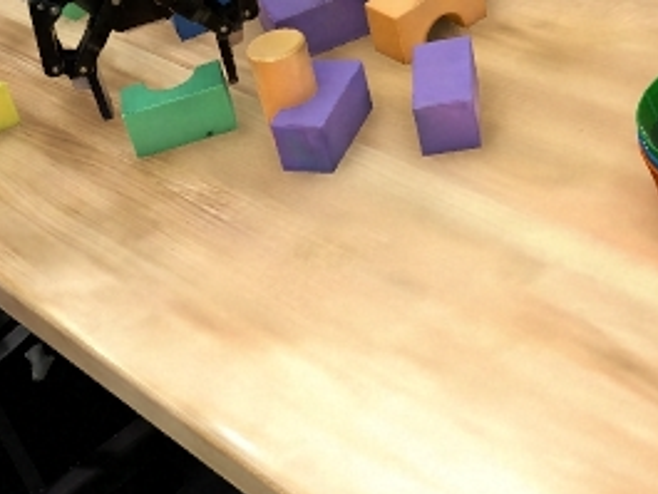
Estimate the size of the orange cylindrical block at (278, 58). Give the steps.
Physical size ≈ 5.3 cm
Endpoints: (270, 30), (293, 106)
Size in the image = √((293 − 270)² + (106 − 30)²) = 79 px
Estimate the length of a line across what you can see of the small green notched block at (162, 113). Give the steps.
Physical size ≈ 7.6 cm
Endpoints: (126, 124), (230, 93)
Size in the image = √((230 − 126)² + (124 − 93)²) = 109 px
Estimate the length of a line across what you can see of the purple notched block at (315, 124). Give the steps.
Physical size ≈ 8.9 cm
Endpoints: (287, 170), (357, 59)
Size in the image = √((357 − 287)² + (170 − 59)²) = 131 px
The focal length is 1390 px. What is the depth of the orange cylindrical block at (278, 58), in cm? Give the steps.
Distance from the camera = focal length × physical size / size in the image = 1390 × 5.3 / 79 = 93.3 cm
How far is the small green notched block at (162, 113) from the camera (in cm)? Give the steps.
Distance from the camera = focal length × physical size / size in the image = 1390 × 7.6 / 109 = 96.9 cm
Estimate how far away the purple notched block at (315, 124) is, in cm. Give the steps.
Distance from the camera = focal length × physical size / size in the image = 1390 × 8.9 / 131 = 94.4 cm
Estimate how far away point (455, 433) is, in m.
0.72
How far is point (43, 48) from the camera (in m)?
0.94
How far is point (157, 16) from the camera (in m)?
0.93
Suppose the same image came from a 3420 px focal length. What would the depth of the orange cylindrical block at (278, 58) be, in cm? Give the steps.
Distance from the camera = focal length × physical size / size in the image = 3420 × 5.3 / 79 = 229.4 cm
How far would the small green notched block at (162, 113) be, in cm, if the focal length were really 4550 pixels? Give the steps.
Distance from the camera = focal length × physical size / size in the image = 4550 × 7.6 / 109 = 317.2 cm
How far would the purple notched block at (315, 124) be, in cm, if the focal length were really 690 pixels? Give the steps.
Distance from the camera = focal length × physical size / size in the image = 690 × 8.9 / 131 = 46.9 cm
